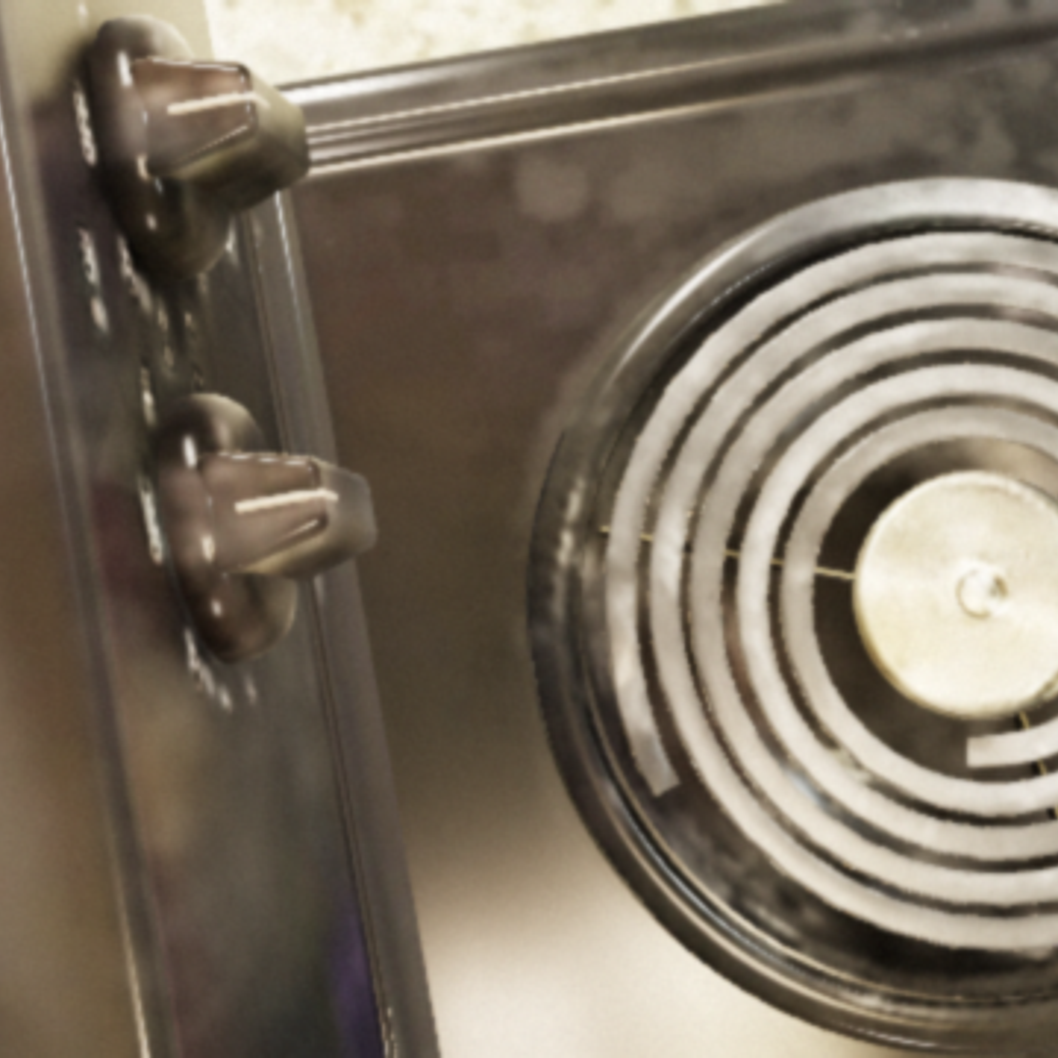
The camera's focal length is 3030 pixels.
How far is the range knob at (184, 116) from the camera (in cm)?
55.5
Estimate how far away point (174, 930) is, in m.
0.503
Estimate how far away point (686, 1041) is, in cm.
77.2
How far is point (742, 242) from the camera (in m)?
0.795
